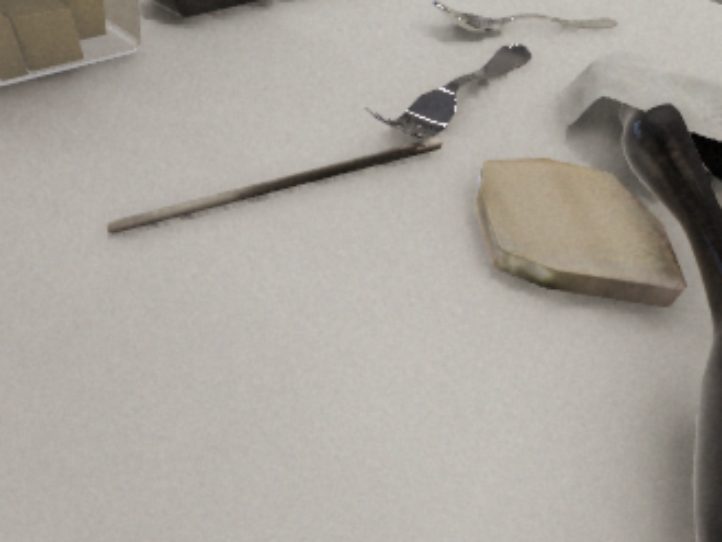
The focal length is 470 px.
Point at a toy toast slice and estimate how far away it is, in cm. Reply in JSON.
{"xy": [536, 229], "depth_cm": 17.5}
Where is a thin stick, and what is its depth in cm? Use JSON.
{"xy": [244, 192], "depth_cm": 18.7}
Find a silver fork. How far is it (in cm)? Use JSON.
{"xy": [435, 108], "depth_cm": 24.8}
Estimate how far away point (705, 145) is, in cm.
24.0
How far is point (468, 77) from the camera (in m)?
0.267
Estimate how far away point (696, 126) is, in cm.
20.2
